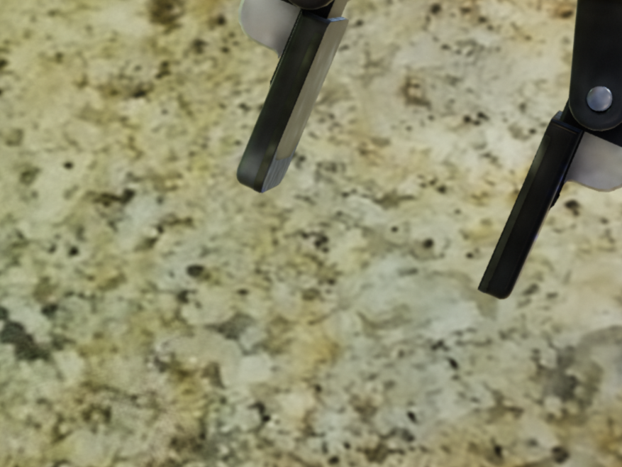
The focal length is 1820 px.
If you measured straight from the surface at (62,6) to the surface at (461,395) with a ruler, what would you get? Roughly 185 millimeters.
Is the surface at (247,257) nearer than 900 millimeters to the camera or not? Yes.
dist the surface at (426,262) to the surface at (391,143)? Roughly 44 millimeters.
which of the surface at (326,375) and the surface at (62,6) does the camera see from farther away The surface at (62,6).
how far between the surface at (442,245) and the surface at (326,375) Roughly 54 millimeters.
